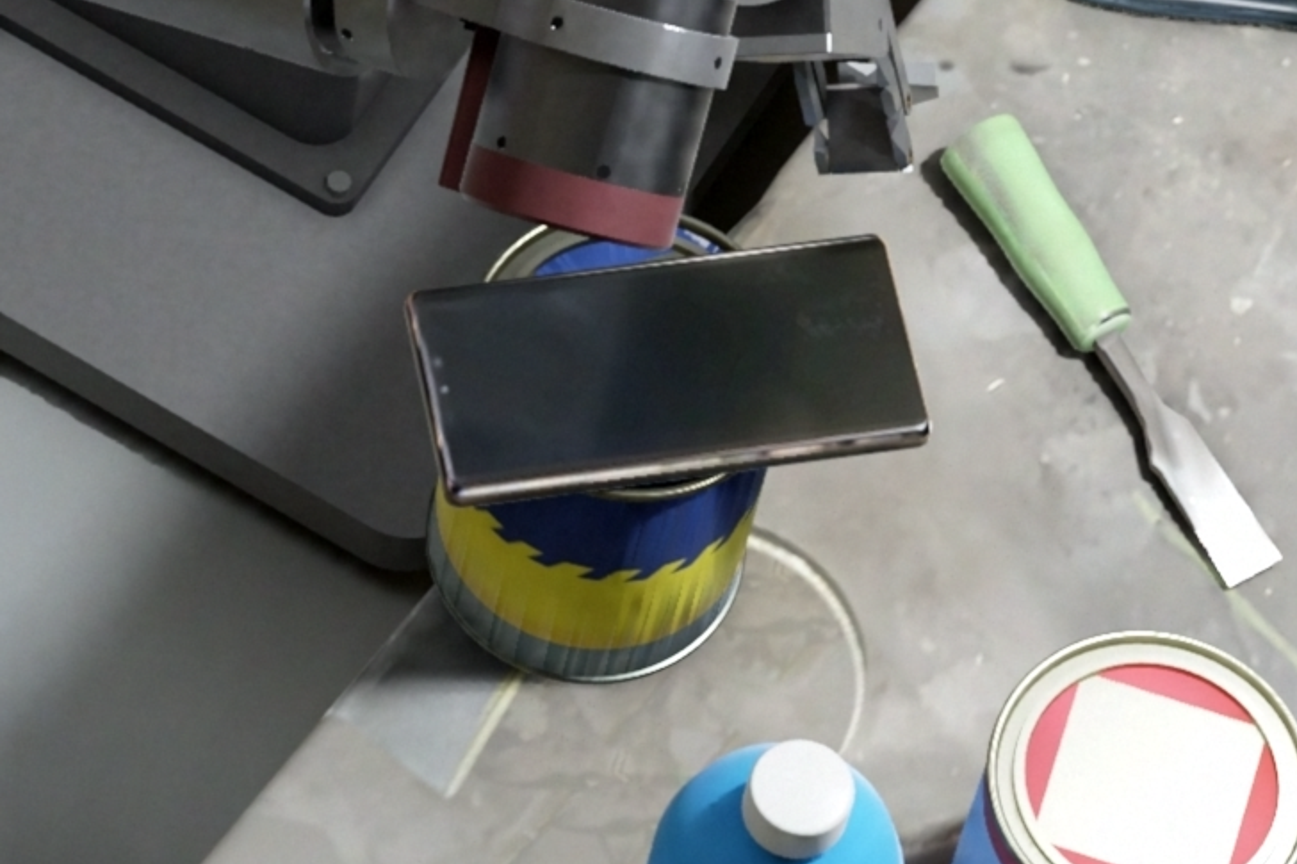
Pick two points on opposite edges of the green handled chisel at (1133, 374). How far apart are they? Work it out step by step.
Actual size: about 18.8 cm
Endpoints: (969, 128), (1262, 568)
Size in pixels = sqrt((1262 - 969)^2 + (568 - 128)^2) = 529 px
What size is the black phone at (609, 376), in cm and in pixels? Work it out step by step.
Actual size: about 16.3 cm
Endpoints: (424, 401), (910, 337)
Size in pixels = sqrt((910 - 424)^2 + (401 - 337)^2) = 490 px
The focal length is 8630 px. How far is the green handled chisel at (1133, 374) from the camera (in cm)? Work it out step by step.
Depth = focal length * actual size / size in pixels = 8630 * 18.8 / 529 = 306.7 cm
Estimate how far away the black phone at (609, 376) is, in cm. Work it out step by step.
Depth = focal length * actual size / size in pixels = 8630 * 16.3 / 490 = 287.1 cm
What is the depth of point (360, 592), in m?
3.546
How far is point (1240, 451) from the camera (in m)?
3.027
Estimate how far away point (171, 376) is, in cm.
352.4
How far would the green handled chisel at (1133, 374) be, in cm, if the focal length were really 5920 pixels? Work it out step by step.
Depth = focal length * actual size / size in pixels = 5920 * 18.8 / 529 = 210.4 cm
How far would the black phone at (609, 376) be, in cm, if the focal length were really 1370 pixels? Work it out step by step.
Depth = focal length * actual size / size in pixels = 1370 * 16.3 / 490 = 45.6 cm
